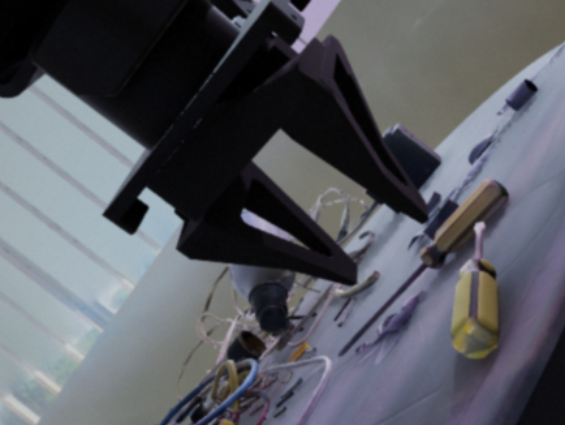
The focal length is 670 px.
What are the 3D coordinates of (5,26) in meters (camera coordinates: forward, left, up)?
(0.229, 0.091, 0.060)

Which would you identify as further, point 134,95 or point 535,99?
point 535,99

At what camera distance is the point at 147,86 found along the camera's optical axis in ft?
0.753

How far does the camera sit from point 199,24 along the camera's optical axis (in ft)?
0.767

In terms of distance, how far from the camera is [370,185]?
0.248 meters

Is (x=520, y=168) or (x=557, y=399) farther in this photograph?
(x=520, y=168)

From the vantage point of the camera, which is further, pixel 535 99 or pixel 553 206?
pixel 535 99

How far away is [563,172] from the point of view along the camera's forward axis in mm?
336

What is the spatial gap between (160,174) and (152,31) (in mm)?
48

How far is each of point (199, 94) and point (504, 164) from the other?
303 millimetres

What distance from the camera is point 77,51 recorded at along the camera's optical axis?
21.9 centimetres

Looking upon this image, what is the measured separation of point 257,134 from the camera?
22.9cm

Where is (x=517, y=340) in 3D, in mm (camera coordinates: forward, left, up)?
(241, -86, -47)

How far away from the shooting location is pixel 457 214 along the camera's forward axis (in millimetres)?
398

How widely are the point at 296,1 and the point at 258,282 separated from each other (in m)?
0.559

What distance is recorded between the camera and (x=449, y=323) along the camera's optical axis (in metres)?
0.325

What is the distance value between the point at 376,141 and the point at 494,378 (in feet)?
0.335
